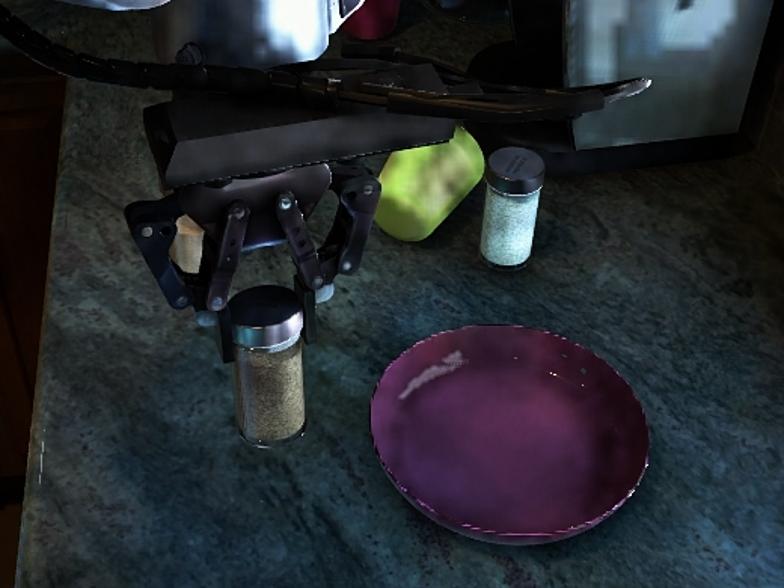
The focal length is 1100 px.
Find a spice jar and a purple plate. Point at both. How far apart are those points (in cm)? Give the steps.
Spice jar: at (505, 243), depth ≈ 86.0 cm
Purple plate: at (572, 460), depth ≈ 73.5 cm
Difference across the image ≈ 15.1 cm
Depth difference = 86.0 − 73.5 = 12.5 cm
Straight-line distance = √(difference across the image² + depth difference²) = √(15.1² + 12.5²) = 19.6 cm
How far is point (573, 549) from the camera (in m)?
0.686
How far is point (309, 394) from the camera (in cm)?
78.3
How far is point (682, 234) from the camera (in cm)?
91.6
